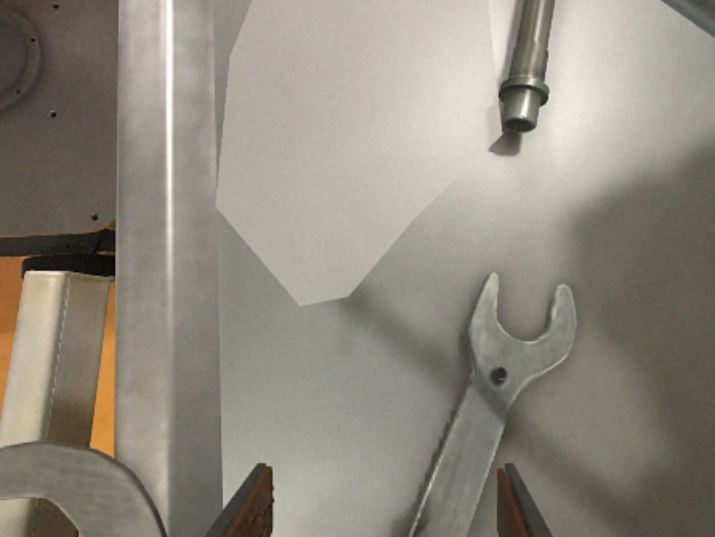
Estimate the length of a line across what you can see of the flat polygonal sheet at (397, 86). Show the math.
Actual size: about 16.7 cm
Endpoints: (227, 86), (496, 86)
Size in pixels = 496 - 227 = 269 px
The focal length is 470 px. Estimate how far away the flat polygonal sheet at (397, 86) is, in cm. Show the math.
Depth = focal length * actual size / size in pixels = 470 * 16.7 / 269 = 29.2 cm
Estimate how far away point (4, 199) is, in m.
0.728
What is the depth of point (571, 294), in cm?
28.0
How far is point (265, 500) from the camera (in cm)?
16.7
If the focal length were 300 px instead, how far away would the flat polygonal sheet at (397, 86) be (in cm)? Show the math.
Depth = focal length * actual size / size in pixels = 300 * 16.7 / 269 = 18.6 cm
